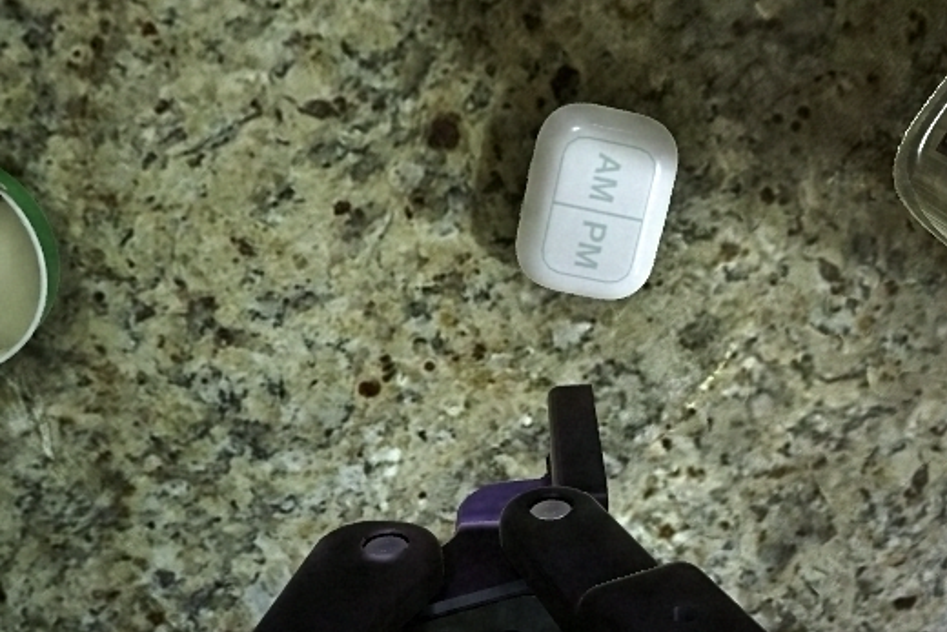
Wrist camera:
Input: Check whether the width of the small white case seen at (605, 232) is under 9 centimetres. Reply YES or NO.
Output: YES
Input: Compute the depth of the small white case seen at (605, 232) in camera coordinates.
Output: 0.327 metres
